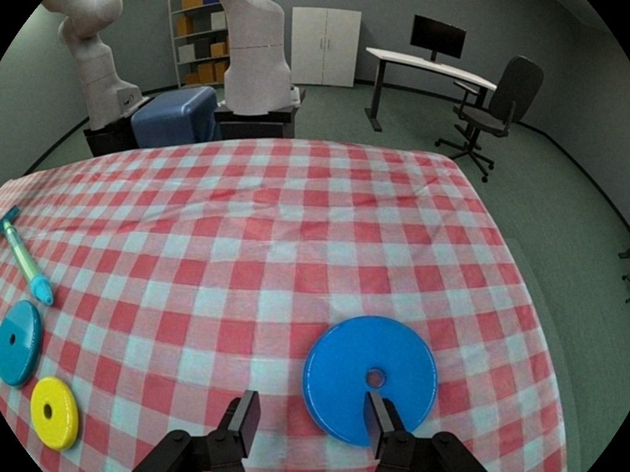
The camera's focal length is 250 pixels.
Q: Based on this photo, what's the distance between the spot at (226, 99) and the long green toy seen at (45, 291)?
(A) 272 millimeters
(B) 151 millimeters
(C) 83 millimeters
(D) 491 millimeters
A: D
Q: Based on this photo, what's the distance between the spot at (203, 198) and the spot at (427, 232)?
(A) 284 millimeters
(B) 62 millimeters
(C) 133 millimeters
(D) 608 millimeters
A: A
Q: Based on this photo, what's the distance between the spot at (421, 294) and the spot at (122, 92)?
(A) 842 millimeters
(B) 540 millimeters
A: A
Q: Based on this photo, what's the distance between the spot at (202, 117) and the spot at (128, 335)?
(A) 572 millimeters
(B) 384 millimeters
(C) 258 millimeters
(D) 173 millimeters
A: A
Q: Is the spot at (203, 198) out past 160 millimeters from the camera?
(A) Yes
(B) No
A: A
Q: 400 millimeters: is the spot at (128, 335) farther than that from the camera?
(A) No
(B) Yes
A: A
